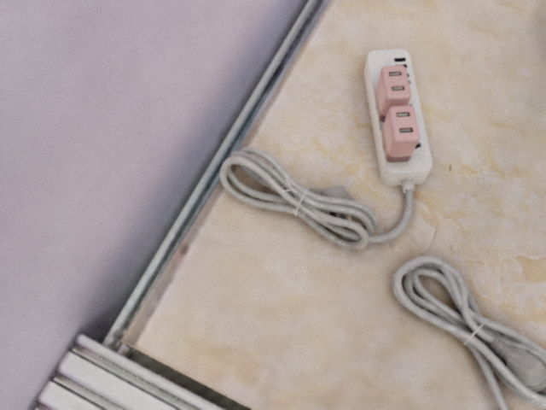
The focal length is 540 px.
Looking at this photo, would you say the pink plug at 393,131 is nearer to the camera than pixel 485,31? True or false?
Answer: True.
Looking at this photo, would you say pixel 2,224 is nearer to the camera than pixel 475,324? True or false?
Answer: True.
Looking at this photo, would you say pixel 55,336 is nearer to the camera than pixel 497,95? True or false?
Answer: True.
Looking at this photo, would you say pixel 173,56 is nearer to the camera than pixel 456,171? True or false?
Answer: True.
